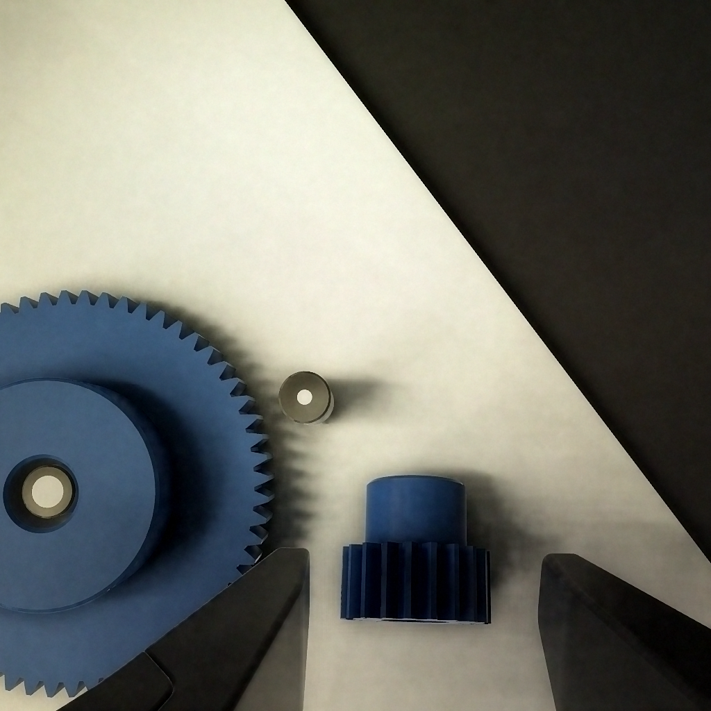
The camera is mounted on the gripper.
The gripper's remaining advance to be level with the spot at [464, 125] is 2.3 in.
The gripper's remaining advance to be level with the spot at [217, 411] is 1.0 in.
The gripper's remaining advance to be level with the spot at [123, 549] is 0.4 in.
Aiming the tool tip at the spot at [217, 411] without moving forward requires 1.2 in left and 0.6 in up.
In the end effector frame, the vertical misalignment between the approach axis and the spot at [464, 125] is 2.4 in up.
